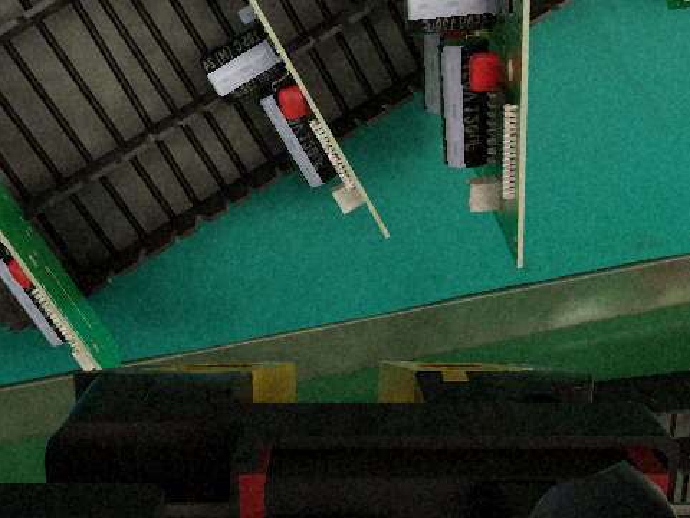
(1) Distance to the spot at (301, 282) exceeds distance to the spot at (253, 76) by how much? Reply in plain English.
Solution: Along the viewing axis, the spot at (301, 282) lies beyond the spot at (253, 76) by 8.5 centimetres.
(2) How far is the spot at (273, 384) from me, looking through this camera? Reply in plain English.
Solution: The distance from the camera to the spot at (273, 384) is 13.9 centimetres.
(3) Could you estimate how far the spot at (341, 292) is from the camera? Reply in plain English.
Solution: From the viewpoint of this photo, the spot at (341, 292) is 37.5 centimetres away.
